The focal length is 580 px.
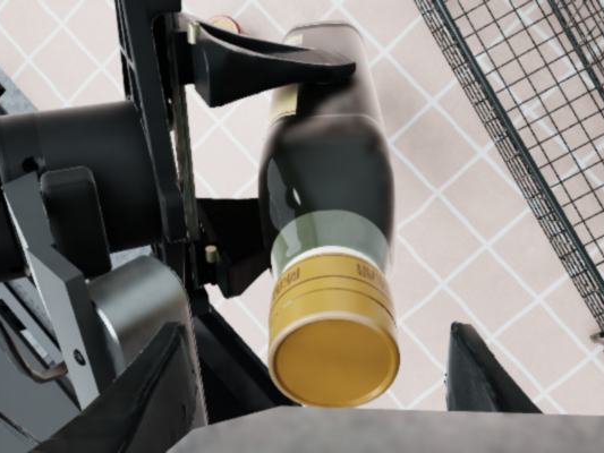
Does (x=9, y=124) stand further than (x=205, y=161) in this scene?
No

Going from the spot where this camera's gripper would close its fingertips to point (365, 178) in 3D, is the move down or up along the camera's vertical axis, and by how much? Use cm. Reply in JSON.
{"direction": "up", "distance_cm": 4.4}

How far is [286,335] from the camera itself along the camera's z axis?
0.455ft

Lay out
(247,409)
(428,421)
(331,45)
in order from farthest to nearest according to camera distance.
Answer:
(247,409) > (331,45) > (428,421)

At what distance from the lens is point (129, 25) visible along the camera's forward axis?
0.630 feet

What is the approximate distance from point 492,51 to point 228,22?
172mm

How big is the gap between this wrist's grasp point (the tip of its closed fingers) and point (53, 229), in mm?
98

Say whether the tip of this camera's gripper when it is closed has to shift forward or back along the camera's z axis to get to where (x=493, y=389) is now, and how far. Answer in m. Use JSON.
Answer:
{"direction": "back", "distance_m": 0.035}

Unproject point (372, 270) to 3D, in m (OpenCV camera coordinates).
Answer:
(0.019, 0.012, 0.154)

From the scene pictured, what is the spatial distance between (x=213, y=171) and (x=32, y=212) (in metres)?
0.24

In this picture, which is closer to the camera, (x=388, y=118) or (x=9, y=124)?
(x=9, y=124)

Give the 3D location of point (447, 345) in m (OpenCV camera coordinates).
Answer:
(0.095, 0.079, 0.381)

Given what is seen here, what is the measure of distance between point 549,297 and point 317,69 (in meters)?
0.23

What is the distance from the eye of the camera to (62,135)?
0.658ft

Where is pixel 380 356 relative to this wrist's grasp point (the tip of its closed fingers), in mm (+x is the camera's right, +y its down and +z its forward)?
(13, 2, -12)

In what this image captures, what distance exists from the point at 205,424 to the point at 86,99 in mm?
312

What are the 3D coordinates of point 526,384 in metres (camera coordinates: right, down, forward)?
(0.144, 0.101, 0.370)

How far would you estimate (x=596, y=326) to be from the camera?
0.36m

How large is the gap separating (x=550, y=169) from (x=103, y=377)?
0.990 feet

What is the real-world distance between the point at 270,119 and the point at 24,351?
0.36 meters

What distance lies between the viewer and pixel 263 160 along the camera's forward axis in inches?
7.46

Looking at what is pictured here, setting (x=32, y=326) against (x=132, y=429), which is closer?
(x=132, y=429)

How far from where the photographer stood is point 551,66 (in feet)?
1.20

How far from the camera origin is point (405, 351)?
387 millimetres

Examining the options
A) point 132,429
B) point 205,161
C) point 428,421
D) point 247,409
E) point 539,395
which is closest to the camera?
point 428,421

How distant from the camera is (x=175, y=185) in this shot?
0.20m

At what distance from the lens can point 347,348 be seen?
14.1 cm
